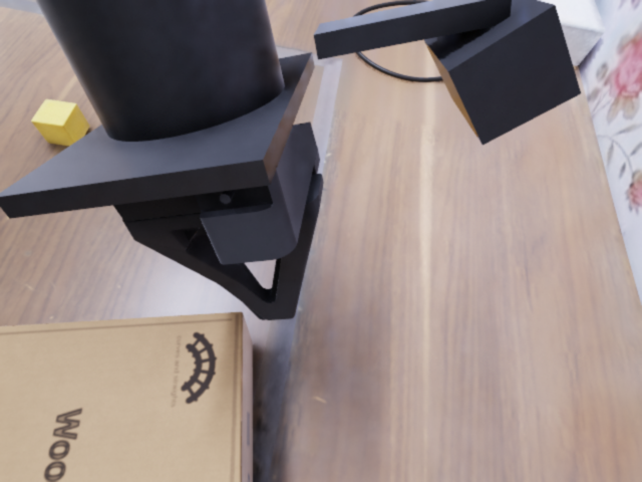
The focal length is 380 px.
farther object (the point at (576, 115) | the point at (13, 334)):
the point at (576, 115)
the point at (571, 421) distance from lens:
252 mm
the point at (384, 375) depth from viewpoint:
256 mm
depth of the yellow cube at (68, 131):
309 mm
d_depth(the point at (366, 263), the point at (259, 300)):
128 mm
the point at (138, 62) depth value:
88 mm
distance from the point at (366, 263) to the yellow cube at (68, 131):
265 mm
